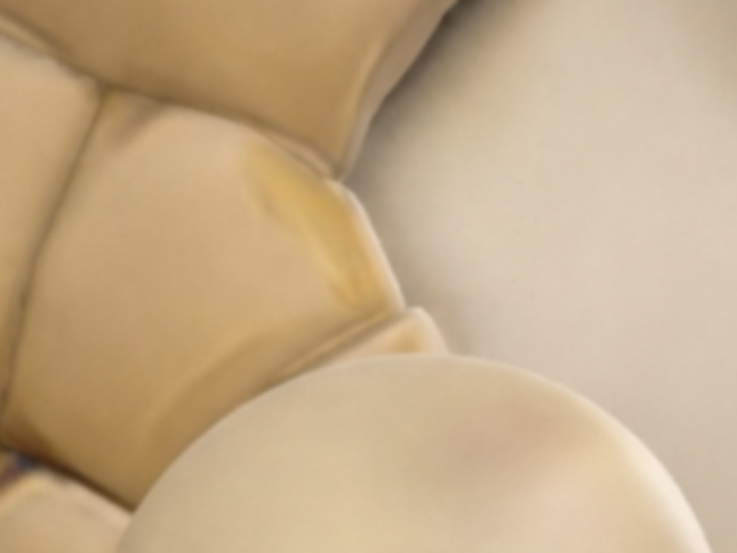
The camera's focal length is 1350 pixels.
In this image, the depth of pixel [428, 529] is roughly 3.6 inches.
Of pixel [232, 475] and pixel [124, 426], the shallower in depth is pixel [232, 475].
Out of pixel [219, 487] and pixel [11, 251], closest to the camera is pixel [219, 487].
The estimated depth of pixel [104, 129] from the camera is 7.1 inches.
